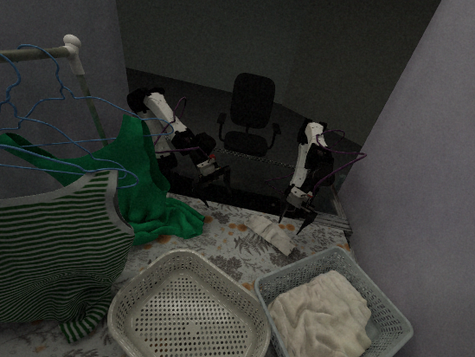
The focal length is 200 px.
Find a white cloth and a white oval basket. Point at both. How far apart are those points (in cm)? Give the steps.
White cloth: at (264, 226), depth ≈ 80.4 cm
White oval basket: at (126, 328), depth ≈ 48.3 cm
Offset across the image ≈ 38.0 cm
Depth offset = 80.4 - 48.3 = 32.1 cm
Straight-line distance = √(offset across the image² + depth offset²) = √(38.0² + 32.1²) = 49.7 cm
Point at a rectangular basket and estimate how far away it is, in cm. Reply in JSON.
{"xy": [371, 331], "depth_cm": 59.1}
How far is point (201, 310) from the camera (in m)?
0.55
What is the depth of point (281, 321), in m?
0.51
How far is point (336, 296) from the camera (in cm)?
59.6
